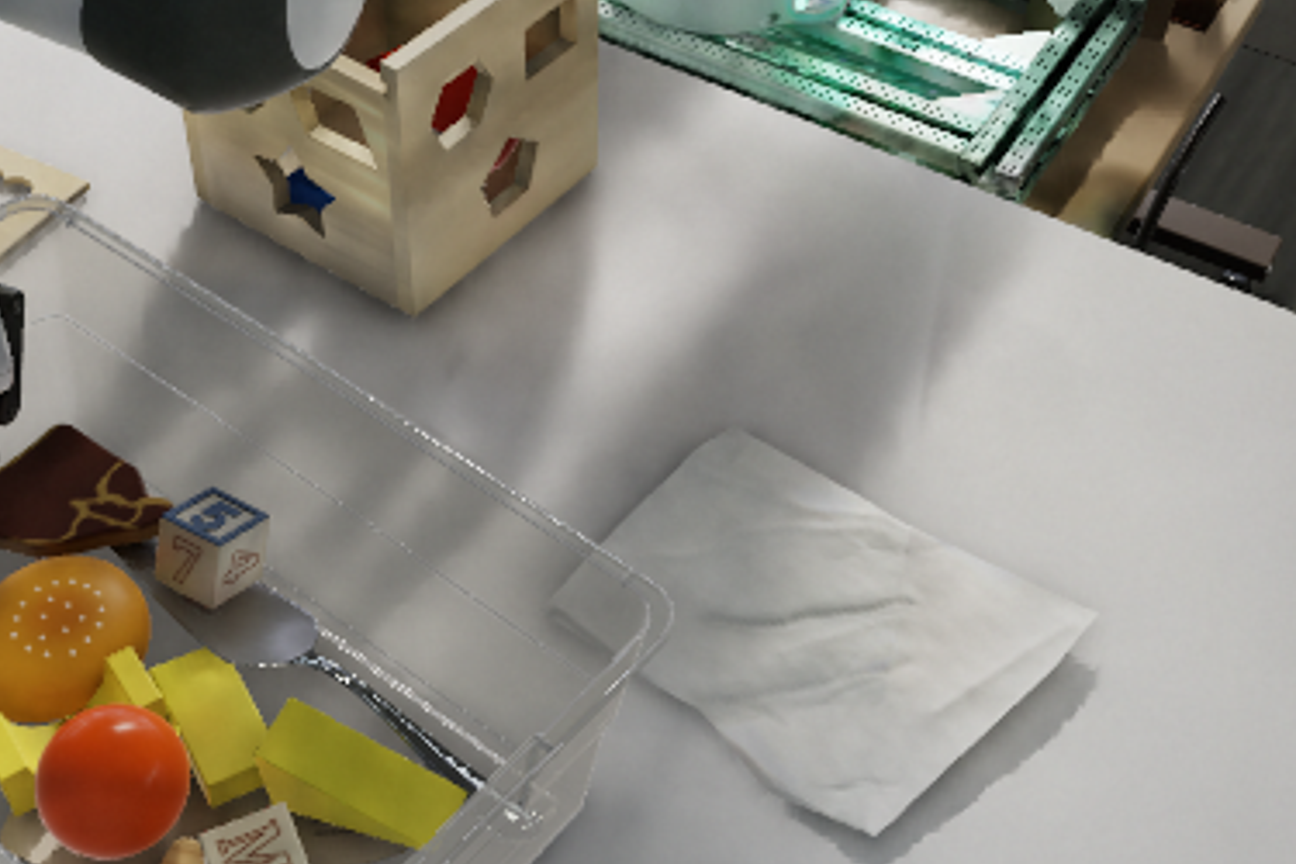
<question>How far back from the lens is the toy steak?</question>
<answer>76.0 cm.</answer>
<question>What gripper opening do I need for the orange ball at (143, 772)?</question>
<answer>5.0 cm.</answer>
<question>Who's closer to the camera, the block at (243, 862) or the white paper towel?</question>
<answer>The block.</answer>
